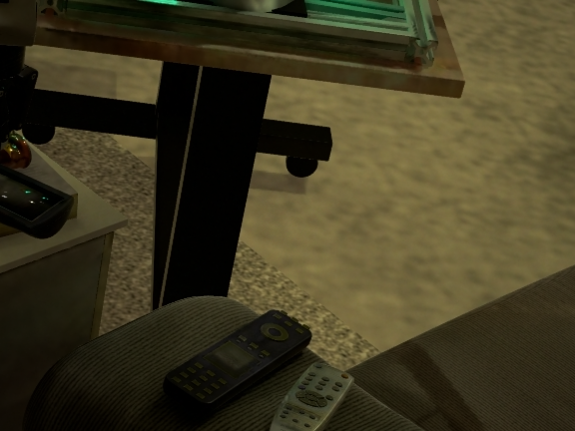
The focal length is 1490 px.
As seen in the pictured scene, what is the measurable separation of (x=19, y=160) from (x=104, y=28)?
0.45 metres

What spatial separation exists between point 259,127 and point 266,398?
62.5 cm

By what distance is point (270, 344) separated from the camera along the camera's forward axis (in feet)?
4.78

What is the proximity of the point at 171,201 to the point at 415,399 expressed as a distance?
858mm

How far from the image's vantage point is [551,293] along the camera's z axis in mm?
2191

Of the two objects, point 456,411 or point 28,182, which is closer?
point 28,182

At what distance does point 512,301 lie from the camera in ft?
7.08

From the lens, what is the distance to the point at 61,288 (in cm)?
147.2

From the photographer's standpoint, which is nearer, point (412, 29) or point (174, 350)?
point (174, 350)

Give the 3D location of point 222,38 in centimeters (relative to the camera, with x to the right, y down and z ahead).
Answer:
(-8.3, -22.6, 189.4)

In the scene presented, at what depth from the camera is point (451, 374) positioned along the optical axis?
1.98 metres

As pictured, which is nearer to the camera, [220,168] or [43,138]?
[220,168]

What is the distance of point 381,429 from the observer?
4.544 feet

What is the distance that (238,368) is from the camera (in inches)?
55.27

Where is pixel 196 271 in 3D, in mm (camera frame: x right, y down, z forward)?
(-128, 79, 2084)

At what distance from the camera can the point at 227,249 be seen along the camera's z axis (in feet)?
6.78

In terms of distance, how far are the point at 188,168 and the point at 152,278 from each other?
52.2cm
